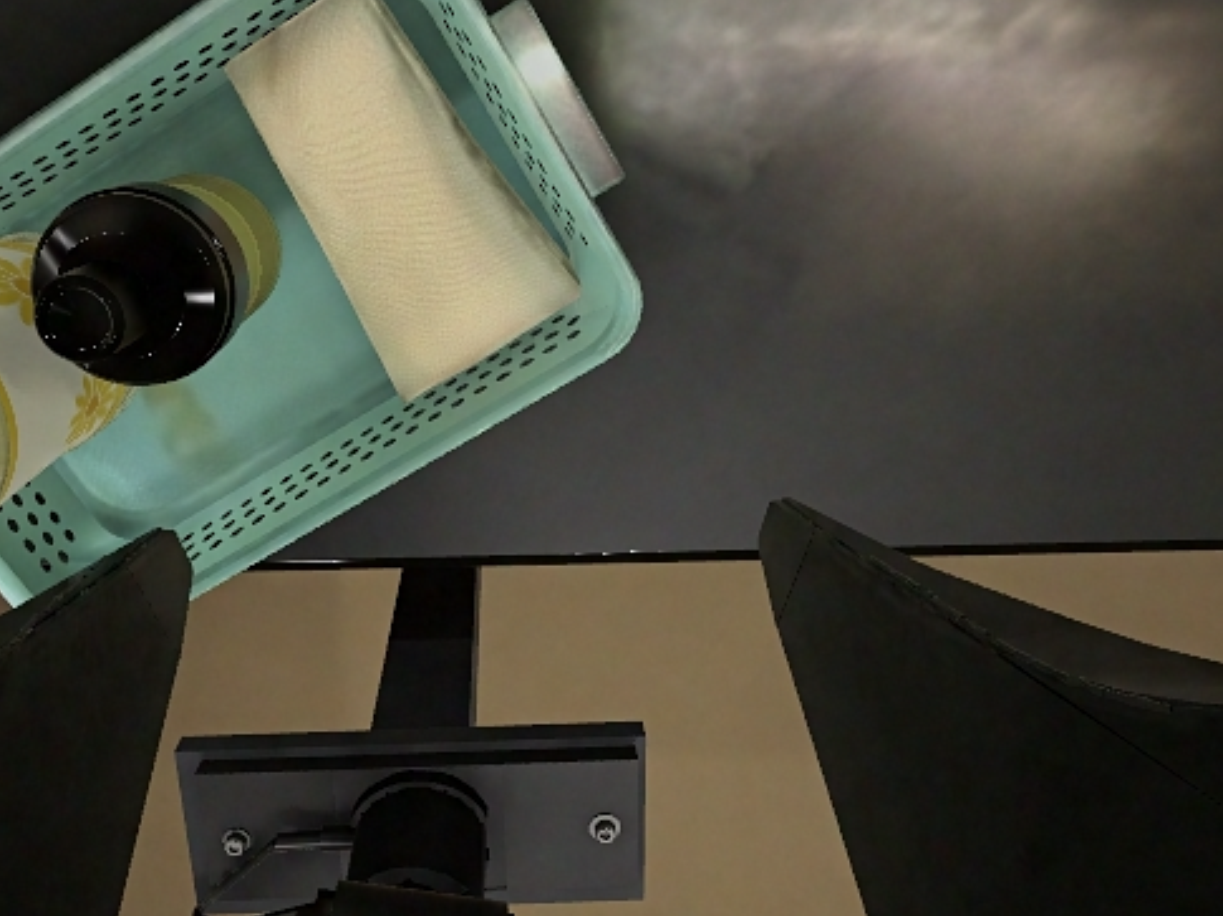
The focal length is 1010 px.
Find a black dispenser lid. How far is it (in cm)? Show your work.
Position in the image: (160, 286)
Edge pixels: (139, 181), (139, 386)
Apparent span = 386 - 181 = 205 px
Physical span ≈ 6.5 cm
Distance = focal length · physical span / apparent span = 1010 · 6.5 / 205 = 32.0 cm
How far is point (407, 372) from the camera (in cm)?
40.1
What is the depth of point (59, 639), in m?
0.109
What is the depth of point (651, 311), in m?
0.426
